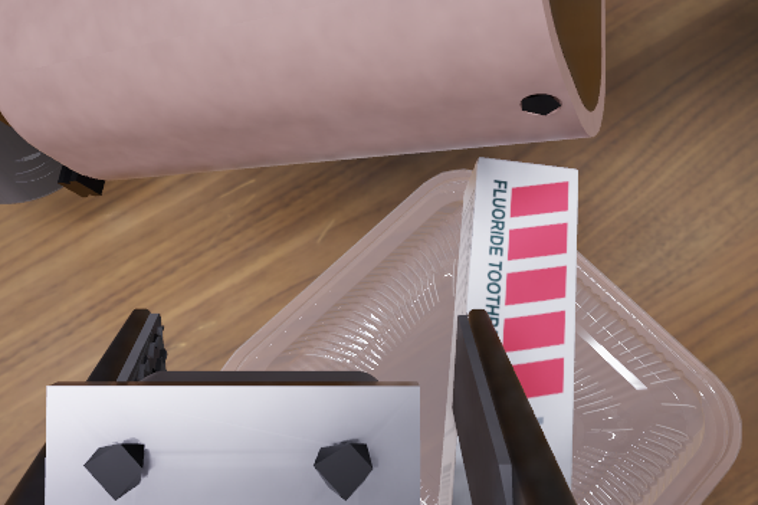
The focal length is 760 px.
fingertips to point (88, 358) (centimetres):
19.5
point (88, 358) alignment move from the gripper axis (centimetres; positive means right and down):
[-10.4, 8.7]
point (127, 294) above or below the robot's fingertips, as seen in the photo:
above
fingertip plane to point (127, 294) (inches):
6.3
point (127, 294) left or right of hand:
left
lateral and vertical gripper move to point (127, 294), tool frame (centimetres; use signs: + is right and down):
[-9.1, 6.6]
